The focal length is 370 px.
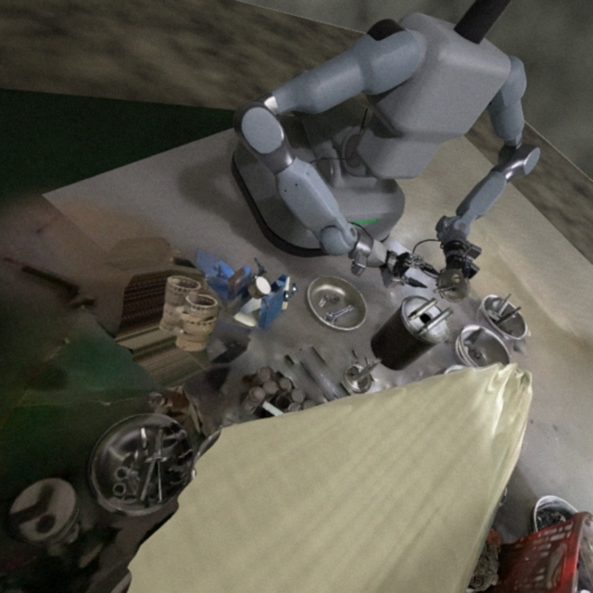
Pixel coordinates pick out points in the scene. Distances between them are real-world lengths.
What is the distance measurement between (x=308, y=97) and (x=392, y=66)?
7.52 inches

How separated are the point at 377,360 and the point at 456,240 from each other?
1.518ft

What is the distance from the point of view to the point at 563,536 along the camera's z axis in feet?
2.68

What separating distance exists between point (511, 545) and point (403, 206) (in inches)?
43.06

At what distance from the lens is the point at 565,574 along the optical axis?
29.11 inches

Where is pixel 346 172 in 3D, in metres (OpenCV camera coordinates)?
(0.168, -0.419, 1.269)

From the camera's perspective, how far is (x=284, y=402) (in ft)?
3.25

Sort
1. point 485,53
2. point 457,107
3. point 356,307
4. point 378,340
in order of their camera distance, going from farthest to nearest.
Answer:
point 356,307
point 378,340
point 457,107
point 485,53

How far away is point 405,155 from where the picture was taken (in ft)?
3.50

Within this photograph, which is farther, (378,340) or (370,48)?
(378,340)

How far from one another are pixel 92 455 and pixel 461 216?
1.24m

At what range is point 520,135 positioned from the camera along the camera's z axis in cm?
125.6

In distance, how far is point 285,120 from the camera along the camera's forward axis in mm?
1457

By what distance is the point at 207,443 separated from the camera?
88.9 cm

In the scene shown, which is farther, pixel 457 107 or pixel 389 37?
pixel 457 107

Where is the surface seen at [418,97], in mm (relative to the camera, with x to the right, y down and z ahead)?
(291, -475, 895)

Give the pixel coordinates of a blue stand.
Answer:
(273,296)

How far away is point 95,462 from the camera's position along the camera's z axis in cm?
81.2
